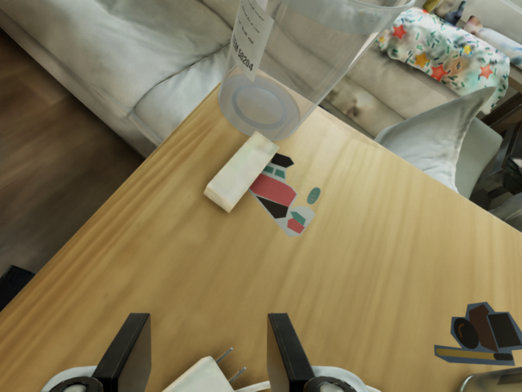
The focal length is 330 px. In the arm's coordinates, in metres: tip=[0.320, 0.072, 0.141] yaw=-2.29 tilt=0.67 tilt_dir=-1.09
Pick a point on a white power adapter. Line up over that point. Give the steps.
White power adapter: pixel (203, 370)
Spot straight below the gripper: (170, 358)
Offset right in the picture ~ 0.014 m
Offset up in the picture ~ -0.007 m
Picture right, in the arm's axes = (cos(yaw), sin(yaw)) = (cos(-2.29), sin(-2.29)) = (-0.659, -0.752)
Picture up, in the arm's axes = (-sin(yaw), cos(yaw)) = (0.752, -0.659)
Move = offset right * picture right + offset up * picture up = 0.014 * (-0.659, -0.752) + (-0.007) * (0.752, -0.659) = (-0.014, -0.006) m
New position = tip + move = (0.320, 0.072) + (-0.014, -0.006) = (0.306, 0.066) m
Length of the move = sqrt((-0.014)**2 + (-0.006)**2) = 0.015 m
Lined up before the move (within 0.02 m)? 0.015 < 0.02, so yes
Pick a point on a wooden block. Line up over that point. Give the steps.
Wooden block: pixel (259, 150)
Spot straight below the gripper: (170, 358)
Offset right in the picture ~ 0.062 m
Offset up in the picture ~ 0.157 m
Picture right, in the arm's axes = (cos(yaw), sin(yaw)) = (cos(-2.29), sin(-2.29)) = (-0.659, -0.752)
Picture up, in the arm's axes = (-sin(yaw), cos(yaw)) = (0.752, -0.659)
Move = offset right * picture right + offset up * picture up = 0.062 * (-0.659, -0.752) + 0.157 * (0.752, -0.659) = (0.077, -0.150) m
New position = tip + move = (0.320, 0.072) + (0.077, -0.150) = (0.397, -0.078) m
Length of the move = sqrt(0.077**2 + (-0.150)**2) = 0.169 m
Lined up before the move (within 0.02 m)? 0.169 >= 0.02, so no
